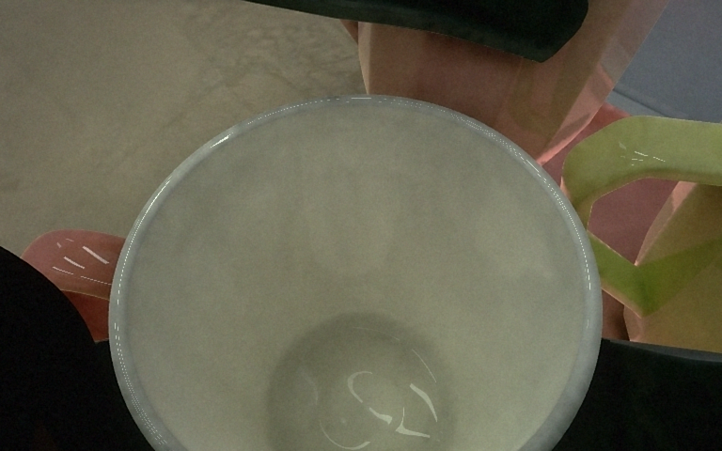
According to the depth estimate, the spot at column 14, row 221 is twenty-three centimetres from the camera.
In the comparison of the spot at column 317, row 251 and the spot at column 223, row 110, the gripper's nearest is the spot at column 317, row 251.
